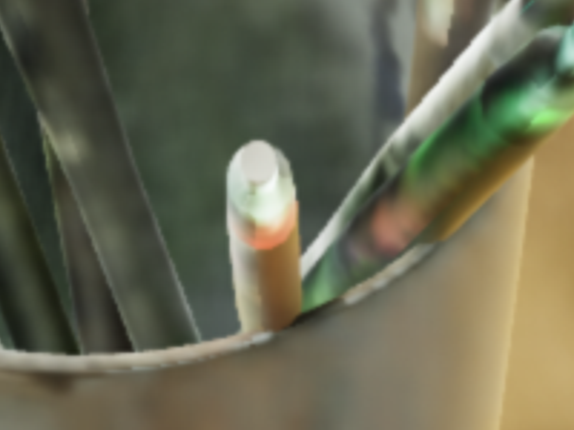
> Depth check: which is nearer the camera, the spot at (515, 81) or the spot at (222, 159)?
The spot at (515, 81)
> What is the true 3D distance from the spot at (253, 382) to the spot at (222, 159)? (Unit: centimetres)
Around 7.7 cm
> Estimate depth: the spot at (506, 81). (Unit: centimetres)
Around 46.2 cm
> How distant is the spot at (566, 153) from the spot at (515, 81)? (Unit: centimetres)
Around 16.4 cm
